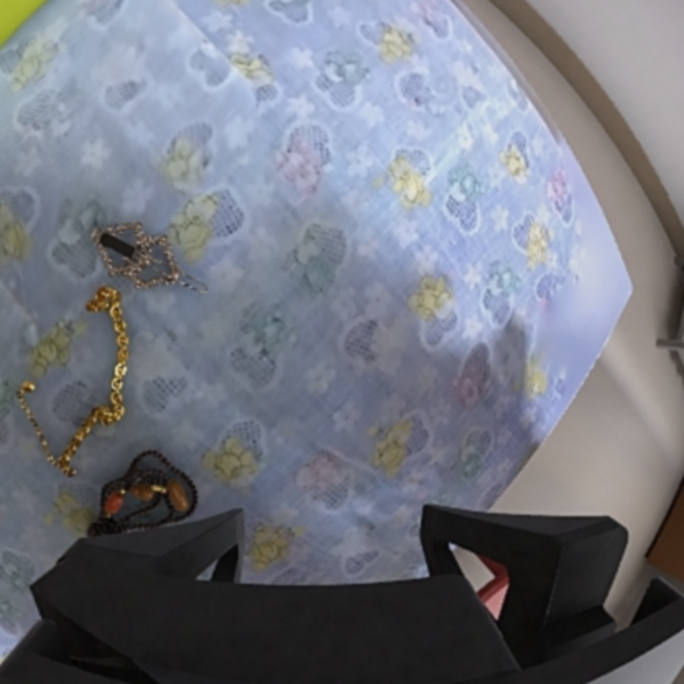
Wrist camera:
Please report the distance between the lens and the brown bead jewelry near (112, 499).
16 centimeters
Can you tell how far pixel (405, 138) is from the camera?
20 centimeters
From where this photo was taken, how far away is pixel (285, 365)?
19 centimeters
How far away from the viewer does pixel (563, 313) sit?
26 centimeters
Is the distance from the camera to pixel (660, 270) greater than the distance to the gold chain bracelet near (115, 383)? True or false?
True
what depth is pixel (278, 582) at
20 centimeters
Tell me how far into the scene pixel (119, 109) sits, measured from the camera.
14 centimeters
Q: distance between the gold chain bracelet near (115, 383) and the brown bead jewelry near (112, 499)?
6 centimeters
